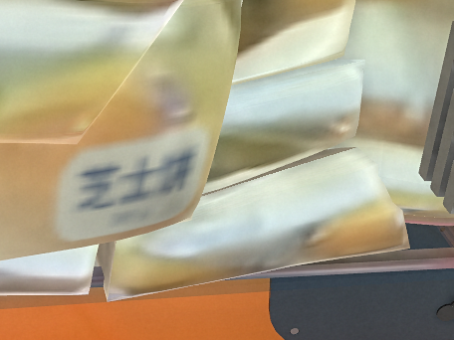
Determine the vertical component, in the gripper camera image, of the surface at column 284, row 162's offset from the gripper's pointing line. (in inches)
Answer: 2.8 down
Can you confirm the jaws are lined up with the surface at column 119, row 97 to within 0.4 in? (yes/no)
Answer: No.
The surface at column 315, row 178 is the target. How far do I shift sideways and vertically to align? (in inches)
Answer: 2.5 to the right / 3.1 down
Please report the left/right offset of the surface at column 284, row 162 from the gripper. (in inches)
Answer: 2.1 to the right
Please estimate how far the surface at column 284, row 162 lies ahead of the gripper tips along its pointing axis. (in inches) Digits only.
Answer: 4.1
